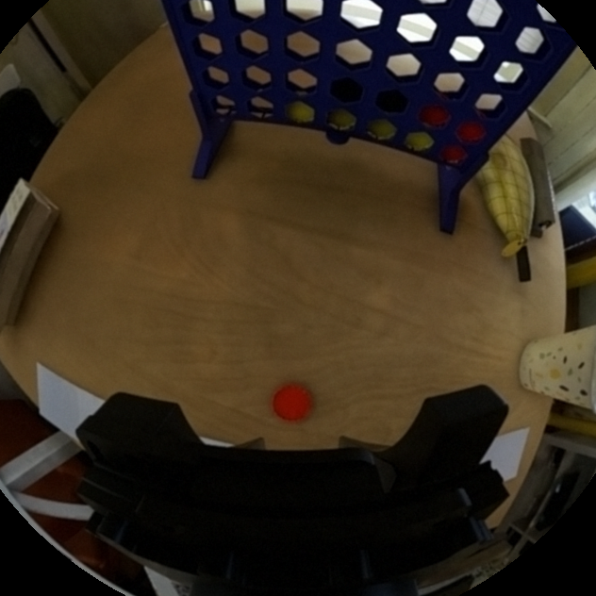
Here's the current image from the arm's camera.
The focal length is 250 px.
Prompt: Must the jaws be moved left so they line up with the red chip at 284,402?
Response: Yes

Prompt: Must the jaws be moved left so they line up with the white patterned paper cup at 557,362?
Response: No

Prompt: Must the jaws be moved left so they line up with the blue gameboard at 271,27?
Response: Yes

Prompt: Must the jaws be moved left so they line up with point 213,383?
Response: Yes

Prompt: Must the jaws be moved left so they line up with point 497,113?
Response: No

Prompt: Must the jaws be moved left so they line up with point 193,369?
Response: Yes

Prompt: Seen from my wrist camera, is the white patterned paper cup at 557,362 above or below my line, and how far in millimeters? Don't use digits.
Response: Nineteen millimetres up

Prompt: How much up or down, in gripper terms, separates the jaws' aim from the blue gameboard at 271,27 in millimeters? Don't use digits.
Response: Two hundred sixty millimetres up

